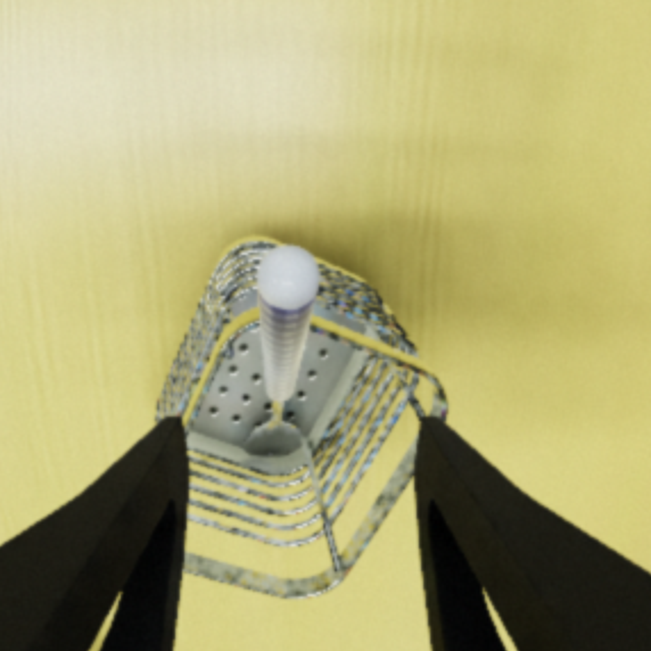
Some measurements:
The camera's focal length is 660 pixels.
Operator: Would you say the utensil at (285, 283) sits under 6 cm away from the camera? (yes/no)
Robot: no
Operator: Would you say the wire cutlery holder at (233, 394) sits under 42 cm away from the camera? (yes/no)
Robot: yes
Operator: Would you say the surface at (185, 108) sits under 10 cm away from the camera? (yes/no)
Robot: no
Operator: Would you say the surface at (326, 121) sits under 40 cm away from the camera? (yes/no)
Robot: yes
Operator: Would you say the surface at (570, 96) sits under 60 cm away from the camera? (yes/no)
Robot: yes
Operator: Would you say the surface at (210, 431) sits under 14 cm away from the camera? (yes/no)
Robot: no
